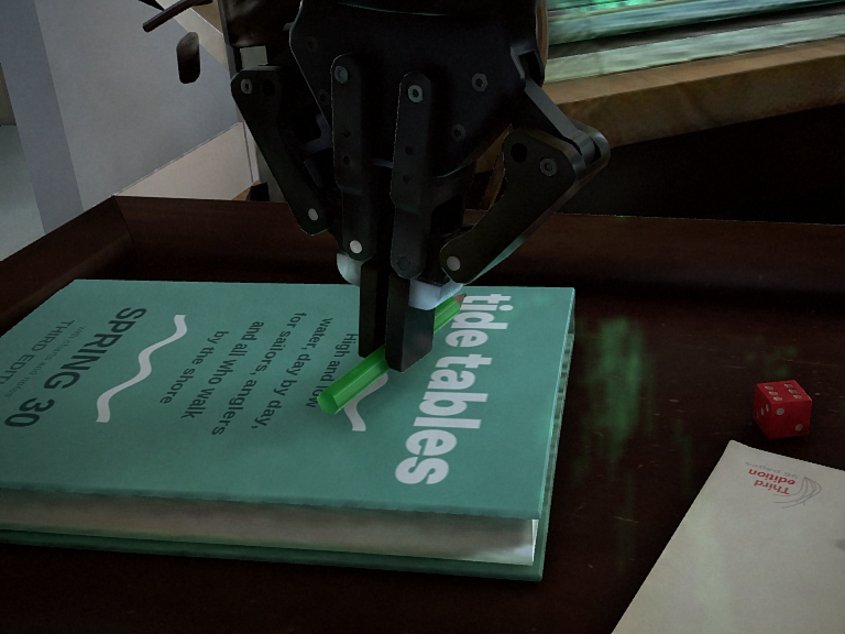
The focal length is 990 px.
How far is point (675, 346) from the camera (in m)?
0.421
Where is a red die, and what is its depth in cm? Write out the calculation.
Position in the image: (787, 416)
Endpoints: (753, 412), (810, 406)
Size in the image = sqrt((810 - 753)**2 + (412 - 406)**2) = 57 px
Actual size ~ 2.1 cm
Distance = focal length * actual size / size in the image = 990 * 2.1 / 57 = 36.5 cm
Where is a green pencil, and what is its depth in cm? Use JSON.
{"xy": [343, 384], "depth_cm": 32.7}
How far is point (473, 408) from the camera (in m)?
0.334
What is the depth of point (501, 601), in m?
0.289
